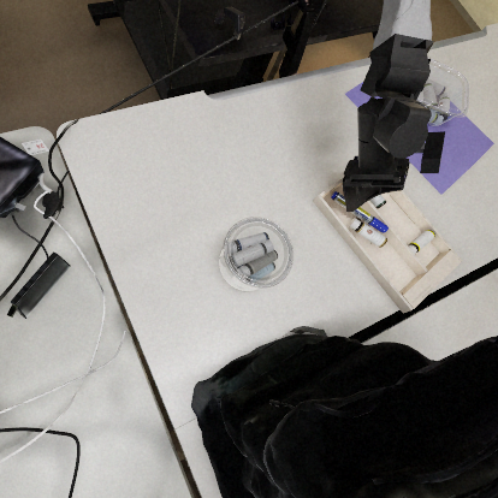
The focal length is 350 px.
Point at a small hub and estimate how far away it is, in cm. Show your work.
Location: (45, 273)
Edges: (17, 311), (62, 258)
Size in the image = √((62 - 17)² + (311 - 258)²) = 70 px
True size ≈ 10.4 cm
Distance from the camera = focal length · true size / size in the image = 350 · 10.4 / 70 = 52.0 cm
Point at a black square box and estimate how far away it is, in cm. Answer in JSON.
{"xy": [5, 181], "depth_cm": 59.3}
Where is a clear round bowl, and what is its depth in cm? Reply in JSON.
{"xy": [225, 273], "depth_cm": 62.9}
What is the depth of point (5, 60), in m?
1.543
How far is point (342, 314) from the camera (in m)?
0.677
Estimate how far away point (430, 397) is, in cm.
26.5
